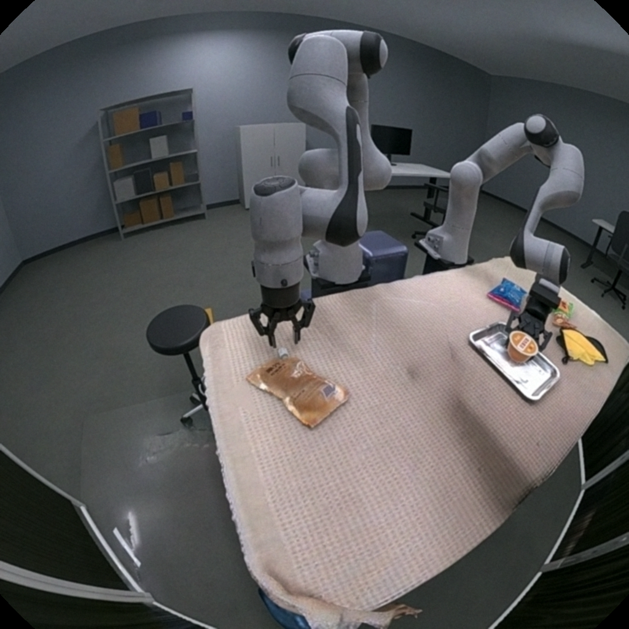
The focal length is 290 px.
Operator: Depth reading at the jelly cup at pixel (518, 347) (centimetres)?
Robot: 57.7
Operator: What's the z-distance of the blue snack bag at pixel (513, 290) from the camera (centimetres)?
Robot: 83.1
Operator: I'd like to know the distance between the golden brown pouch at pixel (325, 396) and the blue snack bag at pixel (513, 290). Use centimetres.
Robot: 76.2
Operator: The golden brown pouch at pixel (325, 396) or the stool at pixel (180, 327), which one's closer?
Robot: golden brown pouch
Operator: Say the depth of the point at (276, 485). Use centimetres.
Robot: 41.2
